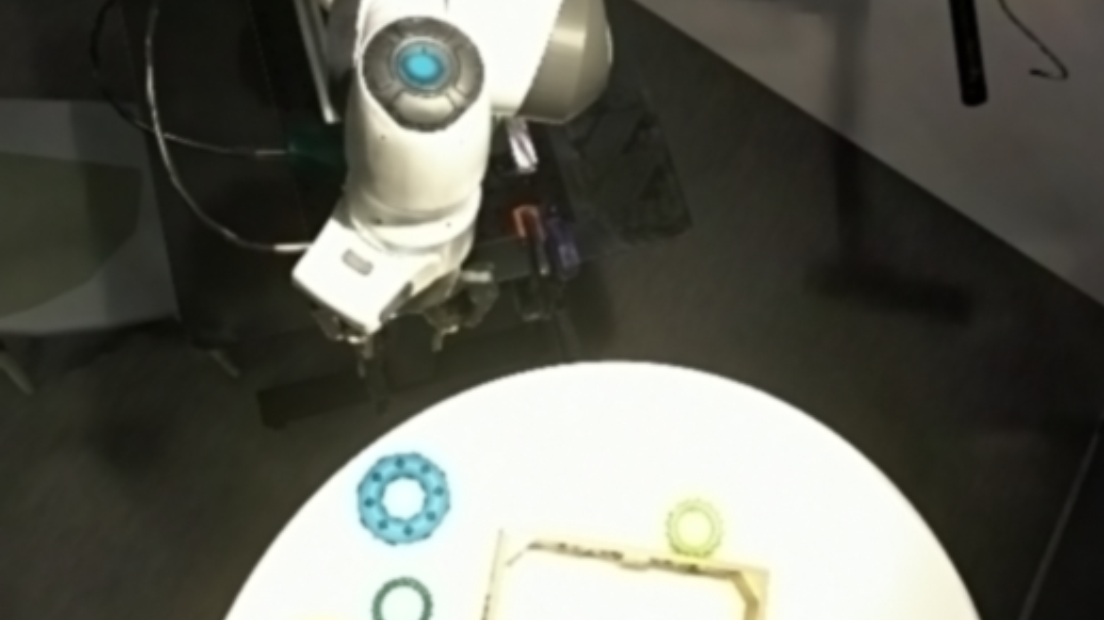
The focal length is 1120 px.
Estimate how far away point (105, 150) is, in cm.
185.2
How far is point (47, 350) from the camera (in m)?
2.148
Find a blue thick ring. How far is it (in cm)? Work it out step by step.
Location: (388, 529)
Opposite edges: (358, 504), (449, 493)
Span in pixels = √((449 − 358)² + (504 − 493)²) = 92 px
True span ≈ 9.4 cm
Distance = focal length × true span ÷ span in pixels = 1120 × 9.4 ÷ 92 = 114.4 cm
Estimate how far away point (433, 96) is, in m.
0.631
